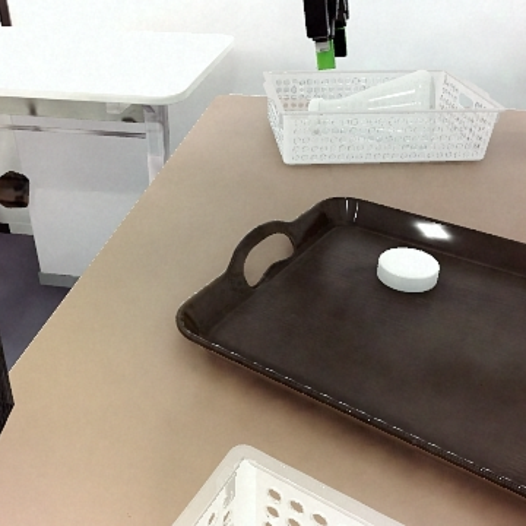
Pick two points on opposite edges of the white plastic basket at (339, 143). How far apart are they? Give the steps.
True size ~ 30.1 cm
Opposite edges: (268, 117), (499, 114)
Size in the image = sqrt((499 - 268)**2 + (117 - 114)**2) = 231 px
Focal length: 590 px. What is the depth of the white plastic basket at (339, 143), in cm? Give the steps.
Distance from the camera = focal length * true size / size in the image = 590 * 30.1 / 231 = 76.9 cm
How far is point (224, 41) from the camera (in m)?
1.468
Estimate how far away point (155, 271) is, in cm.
56.1
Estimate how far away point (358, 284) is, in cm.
53.2
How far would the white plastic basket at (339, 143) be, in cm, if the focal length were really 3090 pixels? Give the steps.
Distance from the camera = focal length * true size / size in the image = 3090 * 30.1 / 231 = 402.6 cm
